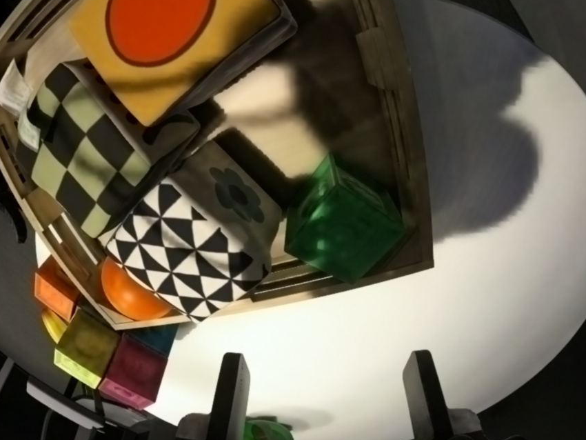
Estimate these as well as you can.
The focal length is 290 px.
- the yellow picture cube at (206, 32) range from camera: 9 centimeters
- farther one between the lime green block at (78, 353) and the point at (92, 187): the lime green block at (78, 353)
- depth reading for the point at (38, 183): 12 centimeters
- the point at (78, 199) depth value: 13 centimeters
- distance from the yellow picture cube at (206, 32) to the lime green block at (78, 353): 28 centimeters
